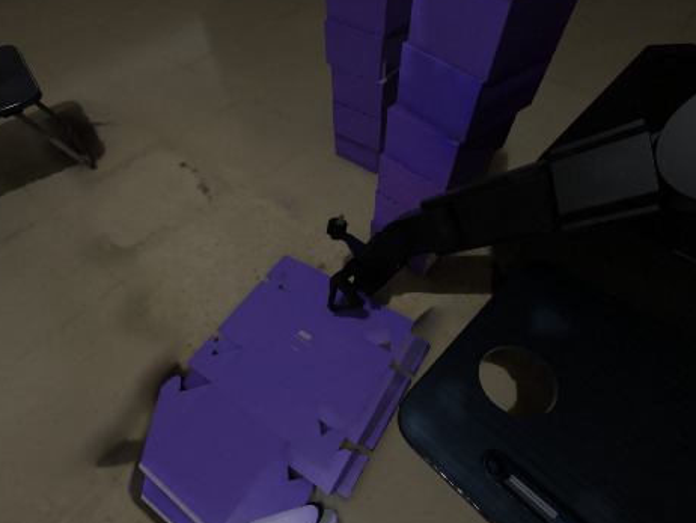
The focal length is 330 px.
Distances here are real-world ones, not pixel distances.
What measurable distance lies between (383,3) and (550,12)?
1.049 feet

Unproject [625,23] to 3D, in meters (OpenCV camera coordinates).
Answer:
(1.063, -0.896, 1.394)

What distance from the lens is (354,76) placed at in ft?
2.41

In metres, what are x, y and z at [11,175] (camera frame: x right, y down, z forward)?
(-0.936, -0.228, 0.907)

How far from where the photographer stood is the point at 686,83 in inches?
26.16

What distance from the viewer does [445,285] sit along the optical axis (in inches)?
26.90

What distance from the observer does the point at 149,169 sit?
3.001 feet

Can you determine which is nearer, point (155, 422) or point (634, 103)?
point (155, 422)

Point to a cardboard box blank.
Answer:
[241, 458]

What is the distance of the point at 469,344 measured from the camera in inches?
16.44

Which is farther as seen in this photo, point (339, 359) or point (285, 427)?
point (339, 359)

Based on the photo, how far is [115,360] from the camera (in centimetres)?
58.6

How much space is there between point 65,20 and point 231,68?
949 millimetres

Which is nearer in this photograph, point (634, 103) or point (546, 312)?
point (546, 312)

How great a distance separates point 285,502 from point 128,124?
1.14m

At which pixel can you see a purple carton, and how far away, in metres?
[344,121], 0.829 metres

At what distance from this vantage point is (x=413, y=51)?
452 millimetres

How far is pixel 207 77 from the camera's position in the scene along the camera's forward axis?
120.6 centimetres

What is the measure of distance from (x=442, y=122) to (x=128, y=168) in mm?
866
